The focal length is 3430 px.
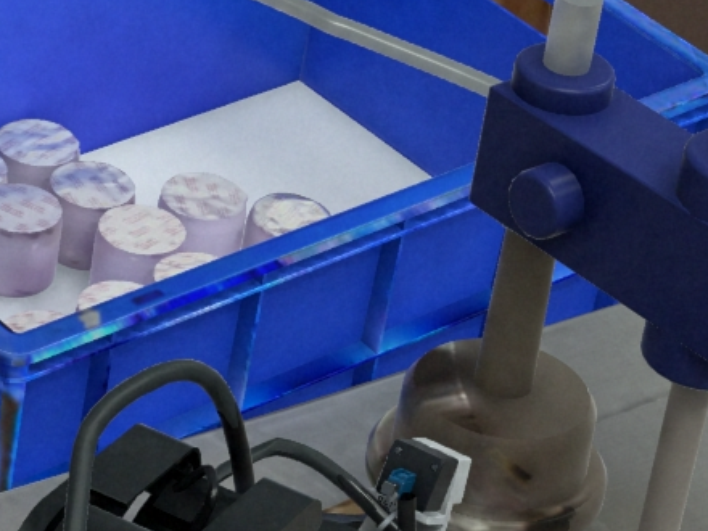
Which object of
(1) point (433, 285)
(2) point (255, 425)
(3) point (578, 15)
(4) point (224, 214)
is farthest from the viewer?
(4) point (224, 214)

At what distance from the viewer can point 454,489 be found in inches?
69.69

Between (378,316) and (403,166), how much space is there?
1.324ft

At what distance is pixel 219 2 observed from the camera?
2585 millimetres

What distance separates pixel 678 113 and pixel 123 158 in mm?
457

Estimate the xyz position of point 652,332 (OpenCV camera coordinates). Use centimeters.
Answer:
(14.8, 3.3, 169.9)

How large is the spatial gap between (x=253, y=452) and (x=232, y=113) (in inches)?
37.37

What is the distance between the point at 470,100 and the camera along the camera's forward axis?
8.391 ft

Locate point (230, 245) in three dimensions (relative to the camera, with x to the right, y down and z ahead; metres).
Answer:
(-0.088, -0.014, 2.438)

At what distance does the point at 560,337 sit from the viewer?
2166mm

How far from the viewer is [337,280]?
7.201ft

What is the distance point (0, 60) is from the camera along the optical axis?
245.0 centimetres

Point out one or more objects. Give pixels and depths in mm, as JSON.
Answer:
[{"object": "press", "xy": [565, 189], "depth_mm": 1700}]

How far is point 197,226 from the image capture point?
241.7 cm

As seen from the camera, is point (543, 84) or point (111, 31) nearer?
point (543, 84)

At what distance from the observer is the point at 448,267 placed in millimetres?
2277

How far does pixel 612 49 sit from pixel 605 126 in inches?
28.56

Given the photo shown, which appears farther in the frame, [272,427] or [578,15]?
[272,427]
